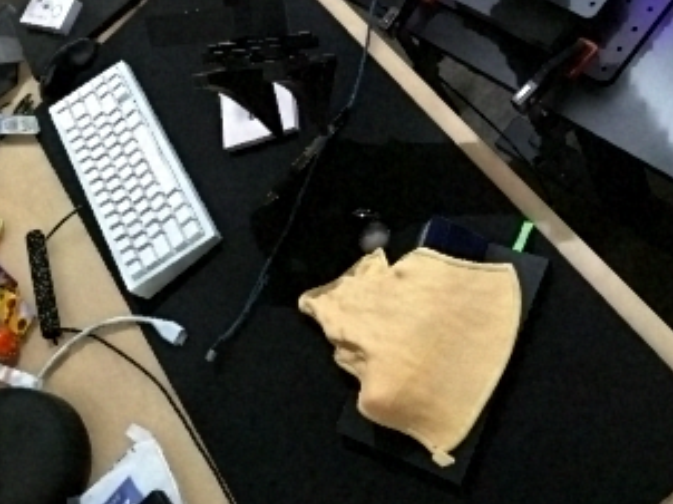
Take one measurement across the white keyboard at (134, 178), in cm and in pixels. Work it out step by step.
True size: about 11.8 cm
Opposite edges: (91, 202), (177, 156)
Apparent size = sqrt((177 - 91)^2 + (202 - 156)^2) = 98 px
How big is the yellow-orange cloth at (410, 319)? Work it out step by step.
True size: about 15.8 cm
Opposite edges: (359, 411), (446, 256)
Apparent size = sqrt((446 - 359)^2 + (411 - 256)^2) = 178 px
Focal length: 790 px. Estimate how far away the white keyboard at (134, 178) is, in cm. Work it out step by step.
Depth = focal length * true size / apparent size = 790 * 11.8 / 98 = 95.1 cm
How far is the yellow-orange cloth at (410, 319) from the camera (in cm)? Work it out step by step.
Depth = focal length * true size / apparent size = 790 * 15.8 / 178 = 70.1 cm
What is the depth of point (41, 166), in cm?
106.7
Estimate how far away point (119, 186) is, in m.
0.945
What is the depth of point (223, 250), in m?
0.898
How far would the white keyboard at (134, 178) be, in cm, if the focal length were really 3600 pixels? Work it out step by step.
Depth = focal length * true size / apparent size = 3600 * 11.8 / 98 = 433.5 cm
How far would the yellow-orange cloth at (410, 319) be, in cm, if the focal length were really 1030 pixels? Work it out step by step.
Depth = focal length * true size / apparent size = 1030 * 15.8 / 178 = 91.4 cm
